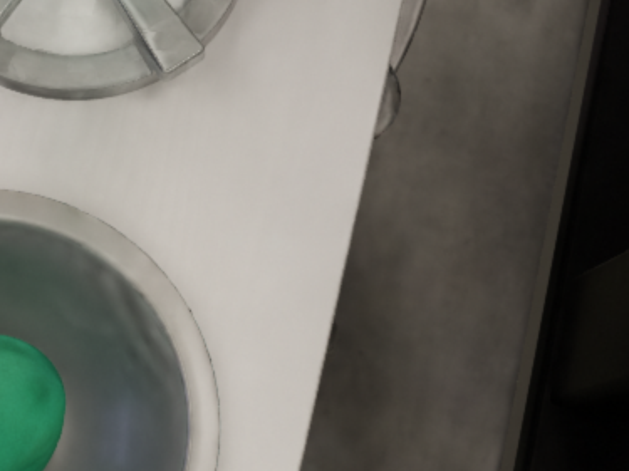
Seen from the camera, the spot at (572, 295) lies at a depth of 40.6 inches.
Seen from the camera, the green ball @ (4, 396) lies at a depth of 22.8 inches.
The straight-line distance between the spot at (69, 128) and the green ball @ (4, 396) is 3.9 inches.
